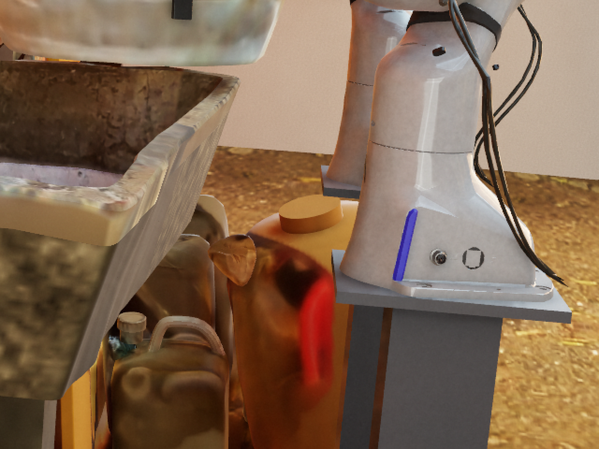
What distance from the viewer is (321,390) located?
276.8cm

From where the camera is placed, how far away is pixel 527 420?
317.8 centimetres

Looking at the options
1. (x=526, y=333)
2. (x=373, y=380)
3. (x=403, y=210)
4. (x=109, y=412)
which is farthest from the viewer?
(x=526, y=333)

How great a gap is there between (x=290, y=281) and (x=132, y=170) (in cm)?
142.1

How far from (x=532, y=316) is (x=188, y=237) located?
56.80 inches

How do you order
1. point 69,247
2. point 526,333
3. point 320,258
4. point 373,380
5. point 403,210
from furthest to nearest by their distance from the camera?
point 526,333
point 320,258
point 373,380
point 403,210
point 69,247

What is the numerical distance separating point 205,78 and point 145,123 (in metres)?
0.099

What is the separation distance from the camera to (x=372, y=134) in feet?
5.241

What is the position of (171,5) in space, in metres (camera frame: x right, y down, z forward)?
(-0.145, -0.249, 1.761)

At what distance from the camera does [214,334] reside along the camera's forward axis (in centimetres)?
280.9

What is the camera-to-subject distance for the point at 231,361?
126.33 inches

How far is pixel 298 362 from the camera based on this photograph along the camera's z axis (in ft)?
9.054

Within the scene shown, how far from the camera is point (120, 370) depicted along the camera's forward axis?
2754mm

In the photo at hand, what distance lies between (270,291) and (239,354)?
0.192 m

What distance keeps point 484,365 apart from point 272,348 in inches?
47.19

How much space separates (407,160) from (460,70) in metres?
0.104

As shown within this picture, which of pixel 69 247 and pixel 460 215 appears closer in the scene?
pixel 69 247

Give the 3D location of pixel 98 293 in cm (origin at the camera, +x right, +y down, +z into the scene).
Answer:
(-16.3, 5.6, 125.9)

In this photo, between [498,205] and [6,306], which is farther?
[498,205]

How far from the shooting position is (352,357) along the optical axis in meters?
2.234

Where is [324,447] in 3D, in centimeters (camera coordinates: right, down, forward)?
(4.5, 40.4, 281.3)

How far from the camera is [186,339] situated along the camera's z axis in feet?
9.385

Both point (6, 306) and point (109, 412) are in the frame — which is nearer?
point (6, 306)
